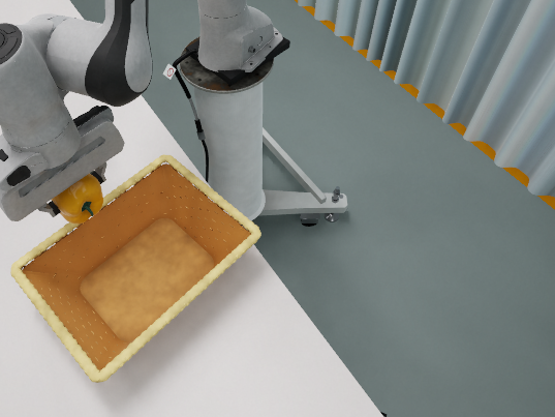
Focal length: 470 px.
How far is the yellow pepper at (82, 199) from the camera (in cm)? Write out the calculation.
Actual size ≈ 7.4 cm
Opposite edges: (61, 215), (101, 187)
Size in the image = √((101 - 61)² + (215 - 187)²) = 49 px
Distance from the camera = focal length · actual size / size in the image = 470 · 7.4 / 49 = 71.0 cm
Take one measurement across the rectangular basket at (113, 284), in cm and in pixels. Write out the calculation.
Actual size ≈ 33.1 cm
Opposite edges: (51, 329), (208, 185)
Size in the image = √((208 - 51)² + (329 - 185)²) = 213 px
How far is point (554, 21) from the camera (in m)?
1.491
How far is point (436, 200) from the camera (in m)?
1.790
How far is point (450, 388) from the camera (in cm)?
138.9
